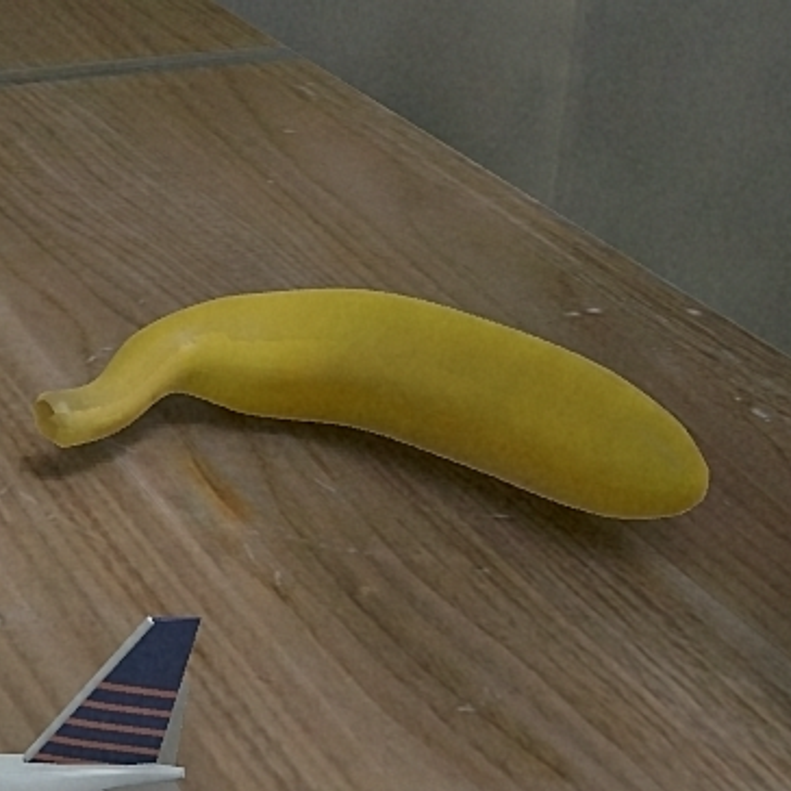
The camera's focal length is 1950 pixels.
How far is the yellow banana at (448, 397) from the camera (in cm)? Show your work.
True size ≈ 14.9 cm
Opposite edges: (115, 355), (684, 428)
Size in the image = √((684 − 115)² + (428 − 355)²) = 574 px
Distance from the camera = focal length × true size ÷ size in the image = 1950 × 14.9 ÷ 574 = 50.6 cm
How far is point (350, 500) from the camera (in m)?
0.51
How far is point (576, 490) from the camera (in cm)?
48.4
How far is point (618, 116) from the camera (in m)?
1.21
